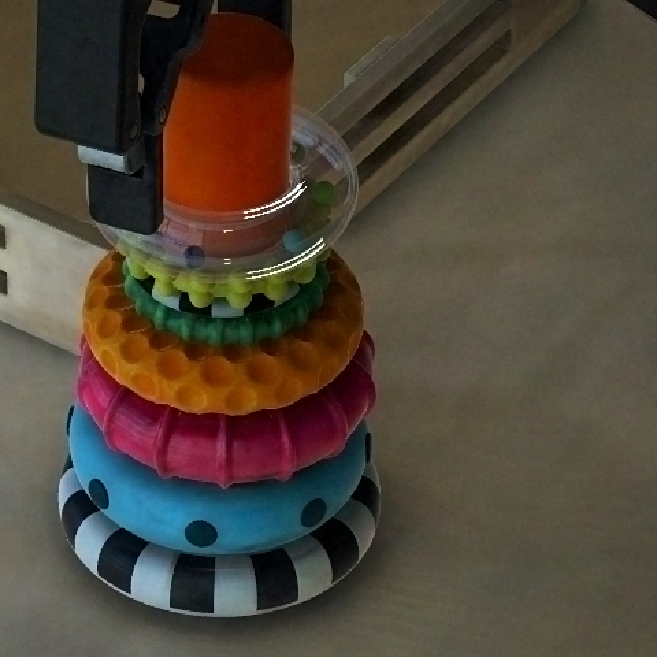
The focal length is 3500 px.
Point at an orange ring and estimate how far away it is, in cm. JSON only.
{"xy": [156, 351], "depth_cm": 107.5}
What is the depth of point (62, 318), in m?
1.227
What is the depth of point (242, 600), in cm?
111.5
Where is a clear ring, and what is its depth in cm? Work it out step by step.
Pixel: (267, 242)
Edge pixels: (153, 271), (350, 153)
Apparent size = √((350 − 153)² + (271 − 153)²) = 230 px
Physical size ≈ 7.4 cm
Distance = focal length × physical size ÷ apparent size = 3500 × 7.4 ÷ 230 = 112.6 cm
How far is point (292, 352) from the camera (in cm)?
107.6
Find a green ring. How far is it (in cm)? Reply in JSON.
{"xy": [258, 326], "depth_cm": 107.5}
